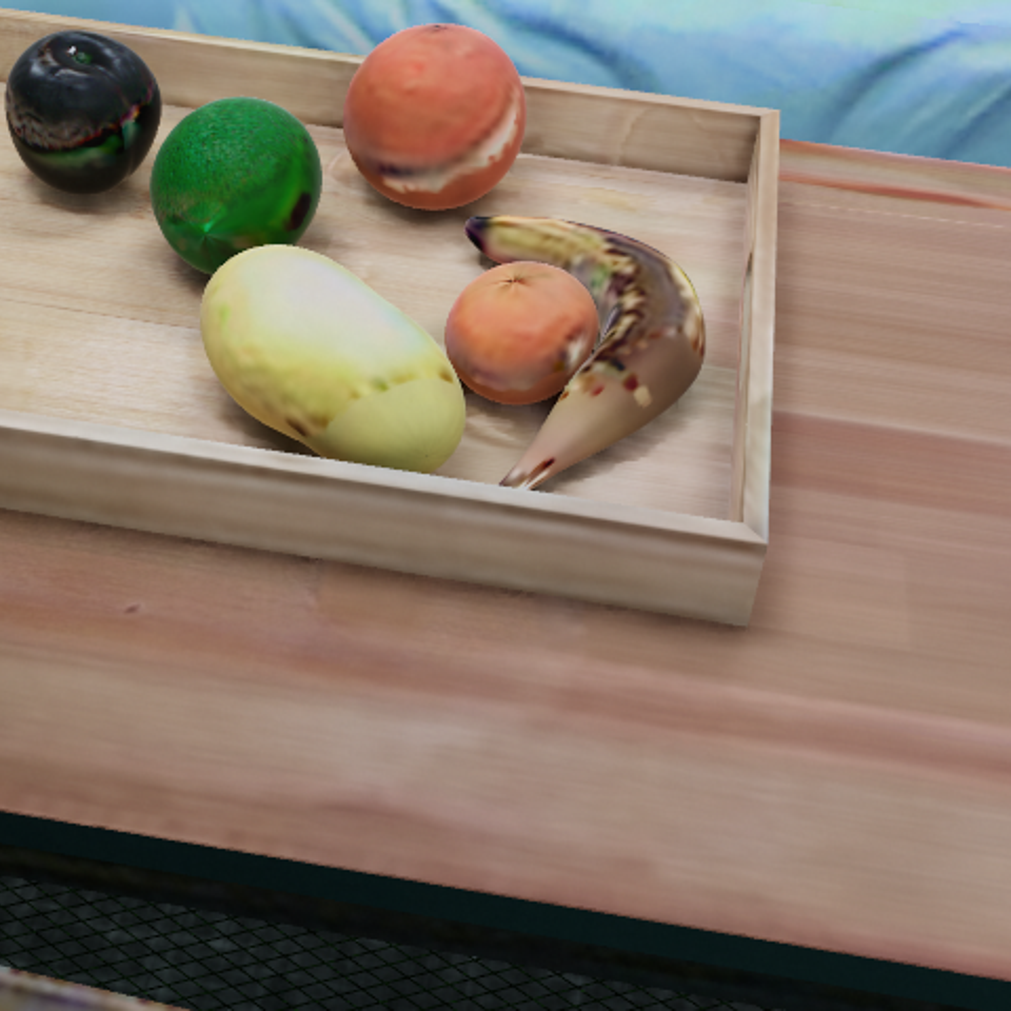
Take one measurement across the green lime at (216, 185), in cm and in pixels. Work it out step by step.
Actual span ≈ 6.7 cm
Opposite edges: (152, 209), (317, 150)
Apparent span = √((317 - 152)² + (209 - 150)²) = 175 px
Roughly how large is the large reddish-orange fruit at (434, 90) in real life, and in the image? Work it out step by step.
Actual span ≈ 7.5 cm
Opposite edges: (434, 23), (434, 210)
Apparent span = 210 - 23 = 187 px
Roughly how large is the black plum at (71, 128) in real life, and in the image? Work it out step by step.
Actual span ≈ 6.5 cm
Opposite edges: (44, 183), (115, 40)
Apparent span = √((115 - 44)² + (183 - 40)²) = 160 px
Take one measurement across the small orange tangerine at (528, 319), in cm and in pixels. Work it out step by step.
Actual span ≈ 5.4 cm
Opposite edges: (473, 391), (565, 272)
Apparent span = √((565 - 473)² + (391 - 272)²) = 150 px
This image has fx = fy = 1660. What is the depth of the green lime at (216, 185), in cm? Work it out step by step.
Distance from the camera = focal length · actual span / apparent span = 1660 · 6.7 / 175 = 63.6 cm
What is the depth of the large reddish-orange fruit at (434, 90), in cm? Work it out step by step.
Distance from the camera = focal length · actual span / apparent span = 1660 · 7.5 / 187 = 66.6 cm
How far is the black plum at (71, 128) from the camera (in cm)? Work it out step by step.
Distance from the camera = focal length · actual span / apparent span = 1660 · 6.5 / 160 = 67.4 cm
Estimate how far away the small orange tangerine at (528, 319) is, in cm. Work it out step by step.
Distance from the camera = focal length · actual span / apparent span = 1660 · 5.4 / 150 = 59.8 cm
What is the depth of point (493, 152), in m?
0.668
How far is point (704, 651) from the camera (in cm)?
51.7
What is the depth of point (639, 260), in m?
0.620
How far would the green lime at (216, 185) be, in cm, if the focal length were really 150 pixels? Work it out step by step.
Distance from the camera = focal length · actual span / apparent span = 150 · 6.7 / 175 = 5.7 cm
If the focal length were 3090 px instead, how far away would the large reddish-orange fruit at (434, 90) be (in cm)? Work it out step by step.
Distance from the camera = focal length · actual span / apparent span = 3090 · 7.5 / 187 = 123.9 cm
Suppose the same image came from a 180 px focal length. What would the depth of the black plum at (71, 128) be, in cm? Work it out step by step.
Distance from the camera = focal length · actual span / apparent span = 180 · 6.5 / 160 = 7.3 cm
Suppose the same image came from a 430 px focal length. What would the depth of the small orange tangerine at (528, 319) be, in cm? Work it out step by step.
Distance from the camera = focal length · actual span / apparent span = 430 · 5.4 / 150 = 15.5 cm
